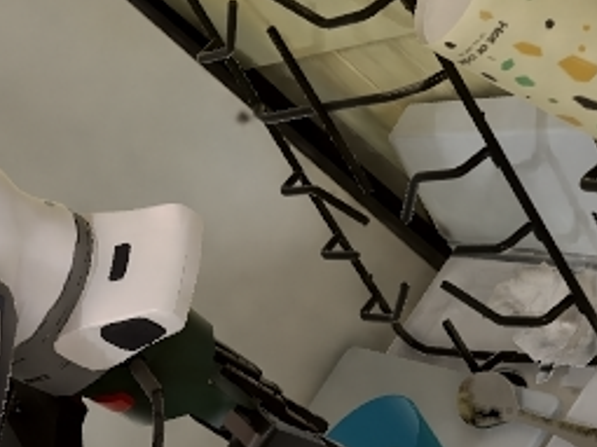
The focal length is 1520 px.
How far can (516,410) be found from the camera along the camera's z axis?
981 mm

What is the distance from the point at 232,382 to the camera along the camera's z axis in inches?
32.10

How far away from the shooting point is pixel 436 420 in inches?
41.65

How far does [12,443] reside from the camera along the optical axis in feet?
2.56

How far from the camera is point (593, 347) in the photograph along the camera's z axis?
1.01m

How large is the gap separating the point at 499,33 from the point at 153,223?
19.3 cm

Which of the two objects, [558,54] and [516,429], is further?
[516,429]

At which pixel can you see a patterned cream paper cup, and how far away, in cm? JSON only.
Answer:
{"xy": [527, 1], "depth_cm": 65.8}

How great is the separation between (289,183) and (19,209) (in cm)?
41.7

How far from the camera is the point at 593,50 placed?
66.9cm

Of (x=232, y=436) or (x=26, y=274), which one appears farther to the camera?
(x=232, y=436)

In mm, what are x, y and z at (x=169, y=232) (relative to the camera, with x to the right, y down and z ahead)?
(-62, 5, 730)

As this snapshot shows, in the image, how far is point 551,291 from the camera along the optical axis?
3.451ft

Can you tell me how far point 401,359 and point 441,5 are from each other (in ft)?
1.64

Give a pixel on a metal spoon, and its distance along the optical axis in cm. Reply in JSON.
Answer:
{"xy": [483, 401], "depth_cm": 102.5}

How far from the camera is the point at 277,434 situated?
0.78 m

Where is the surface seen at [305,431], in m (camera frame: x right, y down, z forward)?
(0.004, 0.113, 0.817)

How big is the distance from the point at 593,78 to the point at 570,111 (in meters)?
0.02

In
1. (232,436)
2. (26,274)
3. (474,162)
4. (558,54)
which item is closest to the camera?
(558,54)
